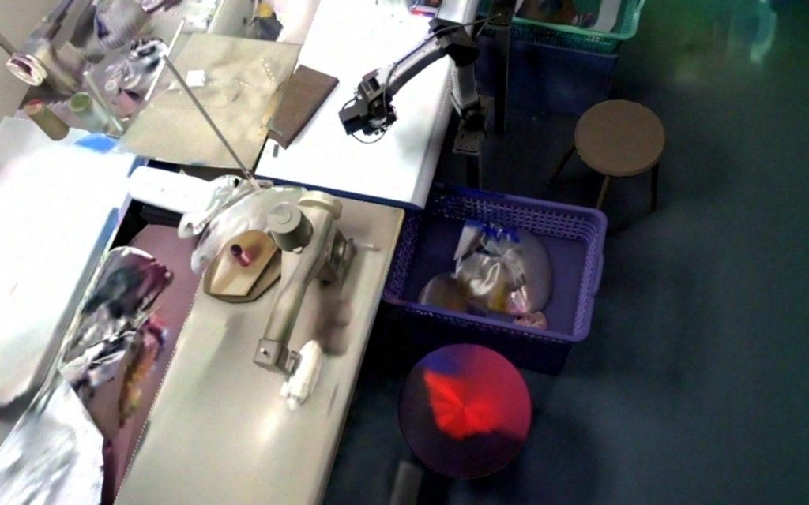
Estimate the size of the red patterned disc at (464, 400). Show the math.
Physical span: about 39.4 cm
Edges: (464, 343), (464, 478)
Apparent span = 478 - 343 = 135 px
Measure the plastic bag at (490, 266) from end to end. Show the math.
Physical span: about 31.4 cm
Edges: (456, 261), (552, 276)
Apparent span = sqrt((552 - 456)^2 + (276 - 261)^2) = 97 px
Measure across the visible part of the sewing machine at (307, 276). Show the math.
Physical span: about 48.4 cm
Edges: (275, 373), (334, 197)
Apparent span = sqrt((334 - 275)^2 + (373 - 197)^2) = 186 px
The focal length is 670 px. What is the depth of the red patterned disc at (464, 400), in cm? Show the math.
Distance = focal length * physical span / apparent span = 670 * 39.4 / 135 = 195.5 cm
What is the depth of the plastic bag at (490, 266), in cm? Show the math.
Distance = focal length * physical span / apparent span = 670 * 31.4 / 97 = 216.9 cm
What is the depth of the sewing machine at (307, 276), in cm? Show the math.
Distance = focal length * physical span / apparent span = 670 * 48.4 / 186 = 174.3 cm
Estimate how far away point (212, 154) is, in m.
2.112
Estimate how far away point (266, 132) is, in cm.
212.2
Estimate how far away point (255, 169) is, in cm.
210.9
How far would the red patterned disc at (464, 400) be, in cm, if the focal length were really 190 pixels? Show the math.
Distance = focal length * physical span / apparent span = 190 * 39.4 / 135 = 55.5 cm
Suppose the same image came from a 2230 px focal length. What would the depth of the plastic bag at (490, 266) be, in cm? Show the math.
Distance = focal length * physical span / apparent span = 2230 * 31.4 / 97 = 721.9 cm
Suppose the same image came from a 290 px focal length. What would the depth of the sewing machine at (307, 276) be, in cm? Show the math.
Distance = focal length * physical span / apparent span = 290 * 48.4 / 186 = 75.5 cm
